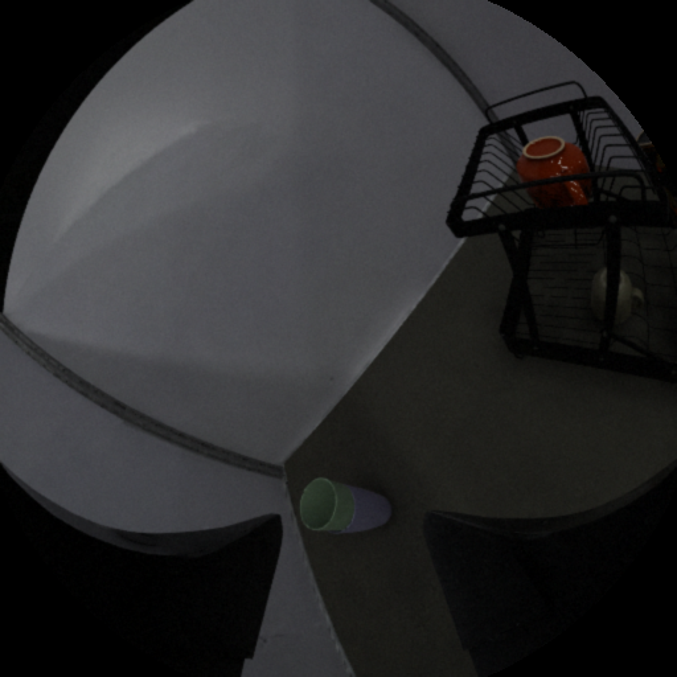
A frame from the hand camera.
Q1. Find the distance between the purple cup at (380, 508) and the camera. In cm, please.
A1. 32.6

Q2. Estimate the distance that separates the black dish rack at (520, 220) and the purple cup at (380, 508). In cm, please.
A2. 40.2

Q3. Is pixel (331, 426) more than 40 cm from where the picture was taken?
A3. Yep.

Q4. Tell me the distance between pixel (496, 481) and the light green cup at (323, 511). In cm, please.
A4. 26.0

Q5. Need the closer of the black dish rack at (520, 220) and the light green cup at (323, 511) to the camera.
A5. black dish rack

